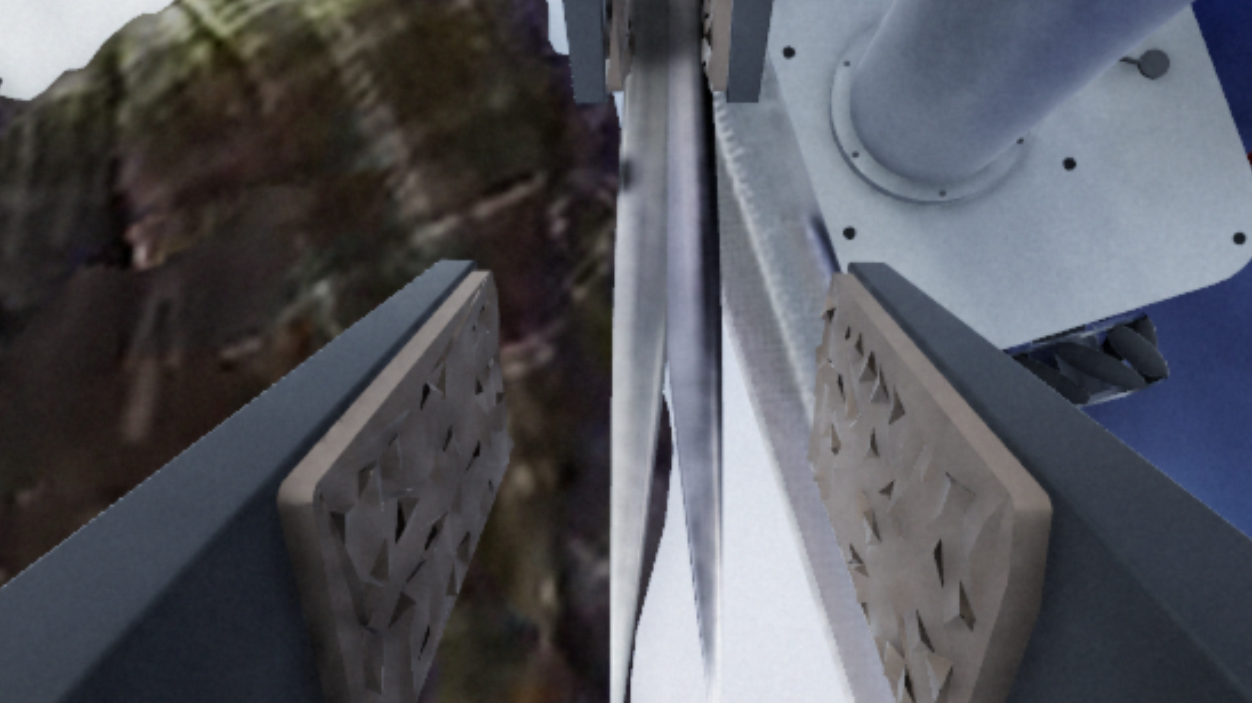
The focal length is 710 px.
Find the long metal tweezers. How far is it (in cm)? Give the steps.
Position in the image: (688, 327)
Edge pixels: (617, 223), (719, 223)
Span in the image = 719 - 617 = 102 px
Actual span ≈ 1.5 cm
Depth = focal length · actual span / span in the image = 710 · 1.5 / 102 = 10.4 cm
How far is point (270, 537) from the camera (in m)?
0.038
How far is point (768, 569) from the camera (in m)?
0.198
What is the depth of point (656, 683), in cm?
19.7
